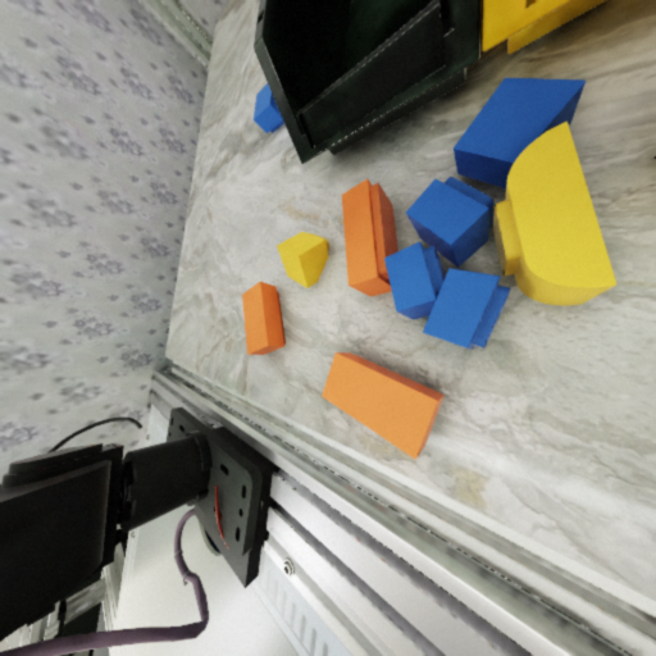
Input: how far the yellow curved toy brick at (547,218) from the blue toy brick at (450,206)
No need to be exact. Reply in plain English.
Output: Straight-line distance, the yellow curved toy brick at (547,218) to the blue toy brick at (450,206): 4 centimeters.
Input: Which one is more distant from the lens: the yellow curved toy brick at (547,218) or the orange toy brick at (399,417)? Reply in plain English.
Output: Of the yellow curved toy brick at (547,218) and the orange toy brick at (399,417), the more remote from the camera is the orange toy brick.
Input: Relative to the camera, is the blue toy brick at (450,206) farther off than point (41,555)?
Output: no
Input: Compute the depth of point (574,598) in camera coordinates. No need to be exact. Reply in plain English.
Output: From the lens, point (574,598) is about 10 centimeters away.
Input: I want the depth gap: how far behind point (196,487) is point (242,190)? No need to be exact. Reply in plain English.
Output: With point (196,487) set to zero depth, point (242,190) sits at 9 centimeters.
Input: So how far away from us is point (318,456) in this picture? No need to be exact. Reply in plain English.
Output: From the viewpoint of this photo, point (318,456) is 19 centimeters away.
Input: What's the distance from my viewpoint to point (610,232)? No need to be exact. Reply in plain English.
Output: The range from the camera to point (610,232) is 9 centimeters.
